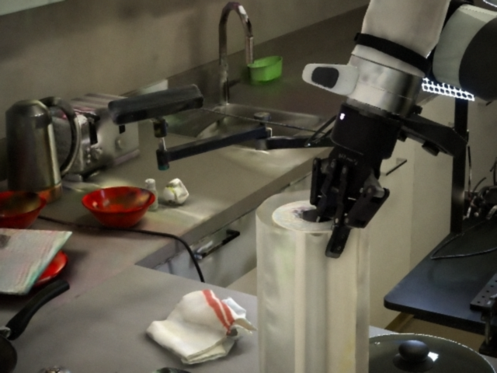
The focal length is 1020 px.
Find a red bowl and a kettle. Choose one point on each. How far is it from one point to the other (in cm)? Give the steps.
Red bowl: at (124, 203), depth ≈ 243.0 cm
Kettle: at (27, 148), depth ≈ 243.9 cm
Difference in the image plane ≈ 26.7 cm
Depth difference = 243.9 - 243.0 = 0.9 cm
Distance = sqrt(difference in the image plane^2 + depth difference^2) = sqrt(26.7^2 + 0.9^2) = 26.7 cm
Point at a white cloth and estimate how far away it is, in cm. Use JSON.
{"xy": [208, 325], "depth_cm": 182.8}
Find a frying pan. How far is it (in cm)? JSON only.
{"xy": [26, 314], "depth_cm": 180.8}
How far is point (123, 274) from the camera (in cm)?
211.3
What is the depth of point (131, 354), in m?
1.799
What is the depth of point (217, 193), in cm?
255.9
